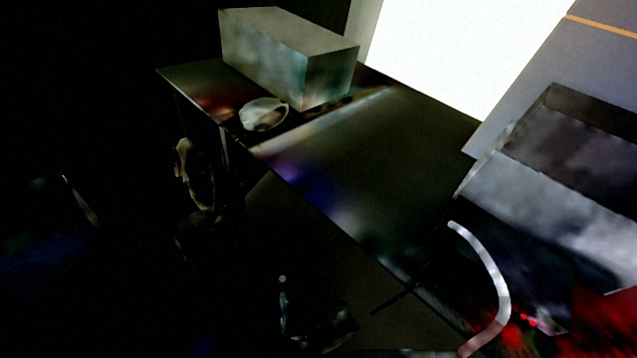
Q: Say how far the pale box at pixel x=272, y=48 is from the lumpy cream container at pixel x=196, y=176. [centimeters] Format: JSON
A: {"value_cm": 43.3}
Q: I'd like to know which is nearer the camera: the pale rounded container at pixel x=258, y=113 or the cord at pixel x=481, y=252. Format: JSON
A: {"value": "cord"}
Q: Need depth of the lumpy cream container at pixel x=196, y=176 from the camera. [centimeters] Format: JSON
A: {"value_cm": 73.6}
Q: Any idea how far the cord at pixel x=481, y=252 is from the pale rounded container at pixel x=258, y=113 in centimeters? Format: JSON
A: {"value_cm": 54.6}
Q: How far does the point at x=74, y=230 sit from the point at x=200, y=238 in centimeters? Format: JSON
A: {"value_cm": 54.2}
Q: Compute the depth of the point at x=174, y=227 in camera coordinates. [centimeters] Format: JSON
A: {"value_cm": 86.7}
